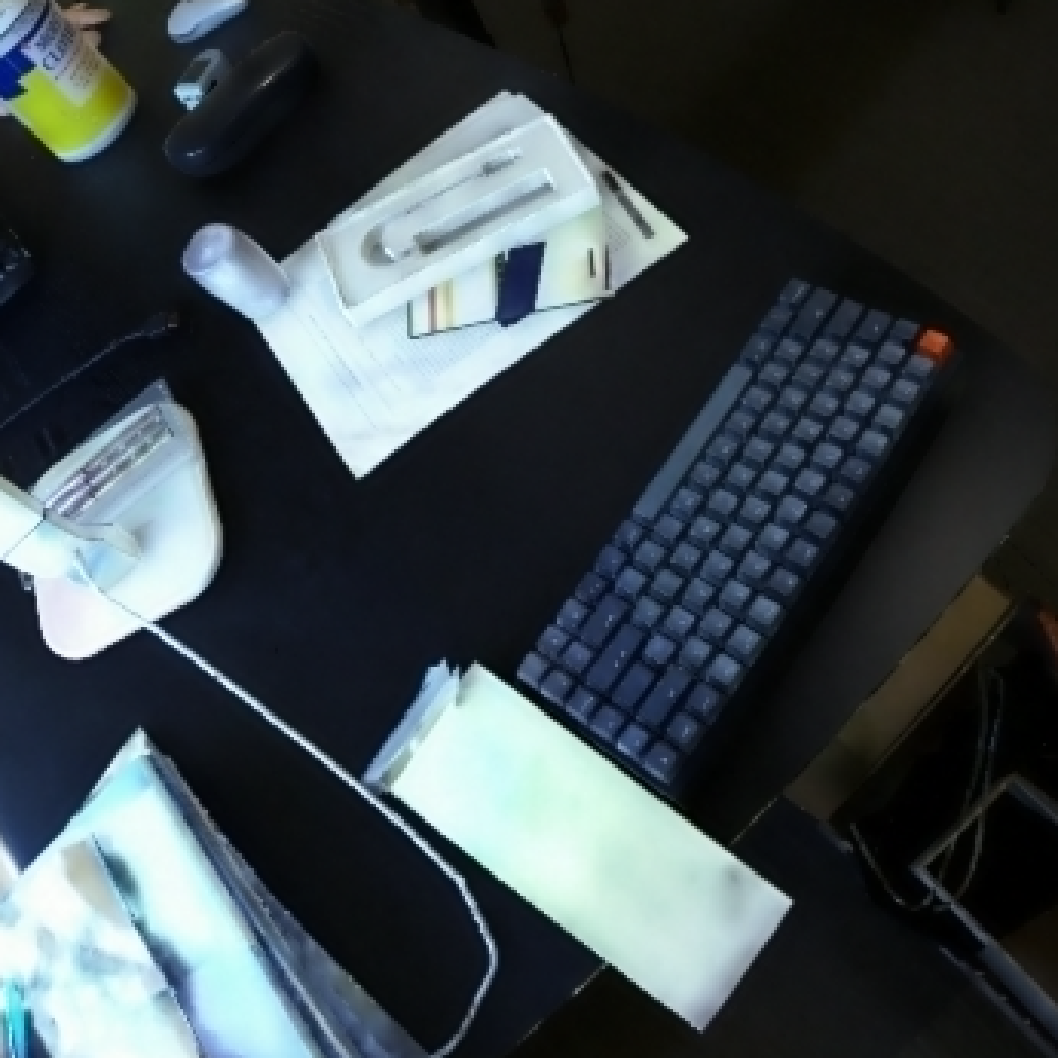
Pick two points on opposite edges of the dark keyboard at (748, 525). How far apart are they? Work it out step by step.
True span ≈ 12.4 cm
Edge pixels: (663, 466), (840, 590)
Apparent span = √((840 − 663)² + (590 − 466)²) = 216 px
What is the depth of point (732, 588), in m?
0.51
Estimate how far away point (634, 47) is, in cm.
160.5
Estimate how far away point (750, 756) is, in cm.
52.2
